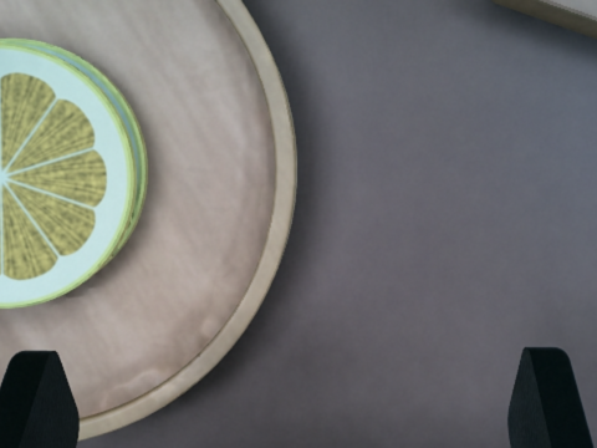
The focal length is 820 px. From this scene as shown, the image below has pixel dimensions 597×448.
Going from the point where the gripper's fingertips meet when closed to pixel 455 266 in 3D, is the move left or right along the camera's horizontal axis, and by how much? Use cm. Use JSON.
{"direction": "right", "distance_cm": 4.0}

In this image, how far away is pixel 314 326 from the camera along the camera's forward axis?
0.206 metres

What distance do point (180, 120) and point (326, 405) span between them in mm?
79

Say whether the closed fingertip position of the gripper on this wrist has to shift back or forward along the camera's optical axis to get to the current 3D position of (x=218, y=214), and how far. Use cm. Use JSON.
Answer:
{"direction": "forward", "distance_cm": 5.1}

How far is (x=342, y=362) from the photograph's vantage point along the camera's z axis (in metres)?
0.206

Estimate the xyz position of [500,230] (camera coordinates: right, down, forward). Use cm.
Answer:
(5.0, 0.2, 20.3)

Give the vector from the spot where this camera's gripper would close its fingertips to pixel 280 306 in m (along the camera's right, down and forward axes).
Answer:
(-0.004, 0.000, 0.065)

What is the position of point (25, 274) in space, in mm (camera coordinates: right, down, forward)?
(-60, 11, 185)

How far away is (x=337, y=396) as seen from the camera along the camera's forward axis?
20.7 cm

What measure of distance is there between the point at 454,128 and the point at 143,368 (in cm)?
9.4

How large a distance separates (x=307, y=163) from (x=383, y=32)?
1.44 inches

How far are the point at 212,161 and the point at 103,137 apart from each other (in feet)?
0.081

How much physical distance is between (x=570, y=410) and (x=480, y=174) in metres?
0.095

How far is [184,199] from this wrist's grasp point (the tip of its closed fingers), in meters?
0.062

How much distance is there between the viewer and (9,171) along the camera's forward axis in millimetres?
183

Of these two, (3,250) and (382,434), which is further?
(382,434)

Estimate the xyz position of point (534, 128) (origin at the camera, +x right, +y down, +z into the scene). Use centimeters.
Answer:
(5.8, -2.3, 20.0)

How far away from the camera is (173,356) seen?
19.4 centimetres

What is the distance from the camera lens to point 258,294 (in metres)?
0.188

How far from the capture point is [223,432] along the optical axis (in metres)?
0.209

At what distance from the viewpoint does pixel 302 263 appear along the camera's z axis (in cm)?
20.5

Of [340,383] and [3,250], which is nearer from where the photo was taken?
[3,250]

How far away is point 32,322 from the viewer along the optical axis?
0.194m

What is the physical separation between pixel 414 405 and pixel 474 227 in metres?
0.047
